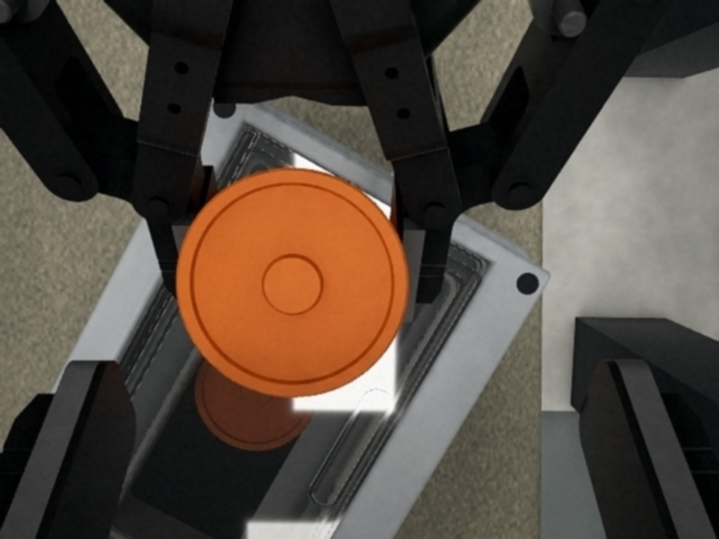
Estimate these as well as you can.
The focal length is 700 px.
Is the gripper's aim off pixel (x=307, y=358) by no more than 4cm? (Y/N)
Y
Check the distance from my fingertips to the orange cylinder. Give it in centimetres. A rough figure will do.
3cm in a straight line.
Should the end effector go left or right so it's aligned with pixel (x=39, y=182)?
Should be left.
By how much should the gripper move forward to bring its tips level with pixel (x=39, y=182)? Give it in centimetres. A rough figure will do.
20cm from the fingertips.
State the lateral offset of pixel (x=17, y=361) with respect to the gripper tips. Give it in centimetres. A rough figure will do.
Maybe 17cm to the left.
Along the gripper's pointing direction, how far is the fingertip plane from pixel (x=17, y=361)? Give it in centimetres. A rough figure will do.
Roughly 15cm.
